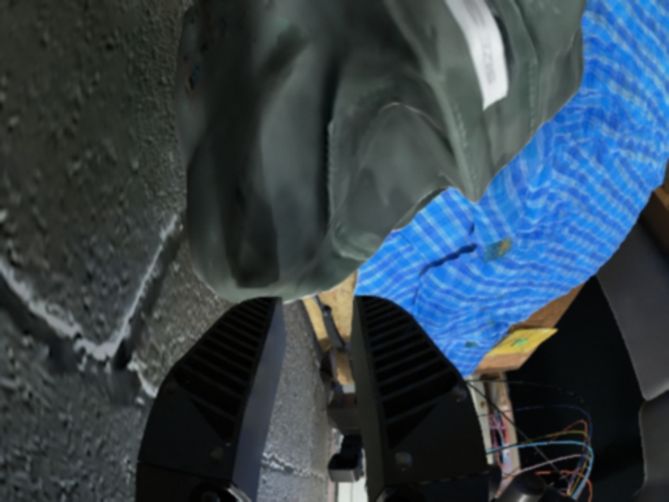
- From this vantage point, how far off is the yellow rectangular panel located at [516, 340]?
- Approximately 50.4 cm
- Can you tell how far the black handled folding razor located at [331, 324] is from the camera?
- Approximately 45.4 cm
- how far the yellow rectangular panel located at [516, 340] from the black handled folding razor located at [331, 324]
- Approximately 34.9 cm
- From the camera's point of view, which is nearer: the spot at [119, 392] or the spot at [503, 184]?
- The spot at [119, 392]
- Tell me the distance from the camera to the spot at [116, 26].
- Approximately 10.1 cm
- Now find how far the spot at [503, 184] is from the spot at [464, 232].
- Approximately 9.0 cm
- From the camera, how far is the spot at [634, 132]?
- Approximately 18.1 cm
